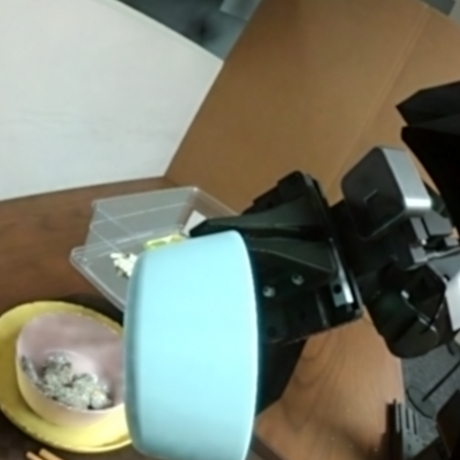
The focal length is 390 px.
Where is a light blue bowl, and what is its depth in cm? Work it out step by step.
Pixel: (204, 363)
Edge pixels: (122, 352), (256, 352)
Span in the image = 256 - 122 = 134 px
Actual span ≈ 5.0 cm
Distance = focal length * actual span / span in the image = 390 * 5.0 / 134 = 14.6 cm
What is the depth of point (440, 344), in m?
0.292
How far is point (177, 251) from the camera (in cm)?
16.5
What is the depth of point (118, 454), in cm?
33.0
